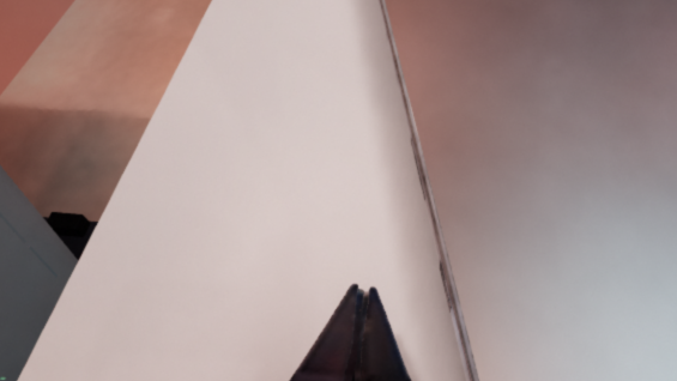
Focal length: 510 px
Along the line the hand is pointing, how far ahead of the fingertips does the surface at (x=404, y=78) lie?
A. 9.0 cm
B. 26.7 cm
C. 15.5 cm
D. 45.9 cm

A

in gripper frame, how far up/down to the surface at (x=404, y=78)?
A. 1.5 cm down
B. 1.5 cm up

B

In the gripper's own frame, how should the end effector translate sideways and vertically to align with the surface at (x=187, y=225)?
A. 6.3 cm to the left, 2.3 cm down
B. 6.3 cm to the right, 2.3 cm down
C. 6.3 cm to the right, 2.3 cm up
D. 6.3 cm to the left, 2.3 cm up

A

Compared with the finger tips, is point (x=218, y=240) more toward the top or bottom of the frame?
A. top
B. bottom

A

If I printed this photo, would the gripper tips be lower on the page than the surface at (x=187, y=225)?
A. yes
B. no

A

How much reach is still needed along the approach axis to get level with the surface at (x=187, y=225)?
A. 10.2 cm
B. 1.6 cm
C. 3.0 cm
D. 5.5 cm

D

